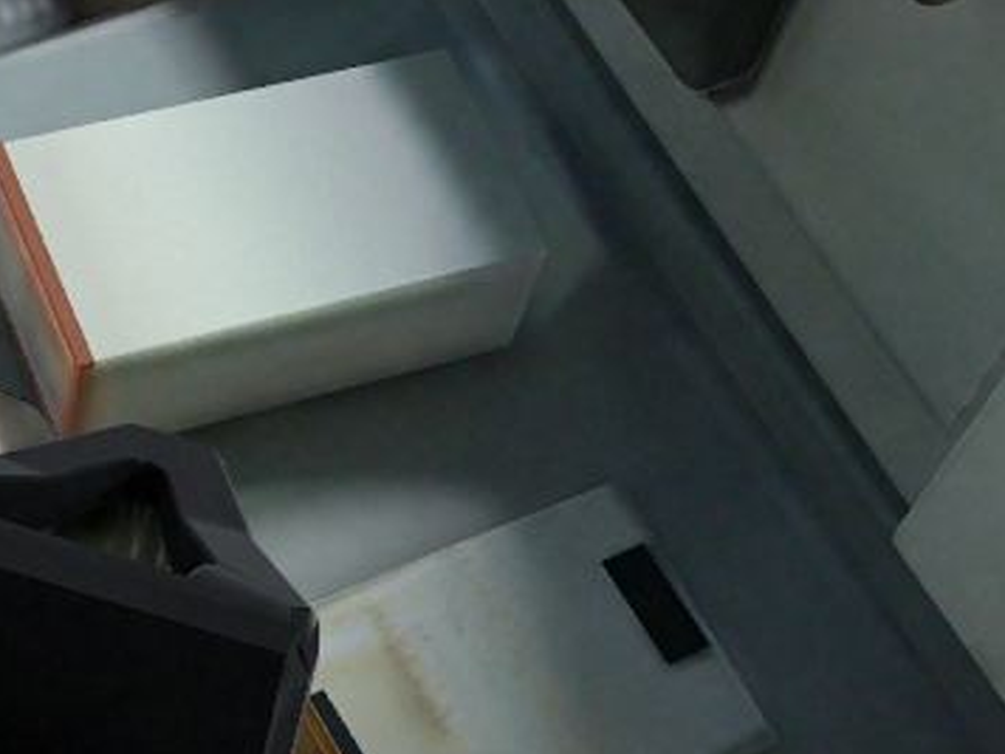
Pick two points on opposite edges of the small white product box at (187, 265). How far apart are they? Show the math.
Actual size ~ 15.8 cm
Edges: (3, 304), (522, 195)
Size in the image = sqrt((522 - 3)**2 + (304 - 195)**2) = 530 px
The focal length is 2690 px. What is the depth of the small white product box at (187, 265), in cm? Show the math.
Depth = focal length * actual size / size in the image = 2690 * 15.8 / 530 = 80.2 cm
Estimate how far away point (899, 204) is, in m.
0.764
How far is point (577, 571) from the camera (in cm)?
81.3
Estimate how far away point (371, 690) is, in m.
0.781
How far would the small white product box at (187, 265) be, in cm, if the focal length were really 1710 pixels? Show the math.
Depth = focal length * actual size / size in the image = 1710 * 15.8 / 530 = 51.0 cm
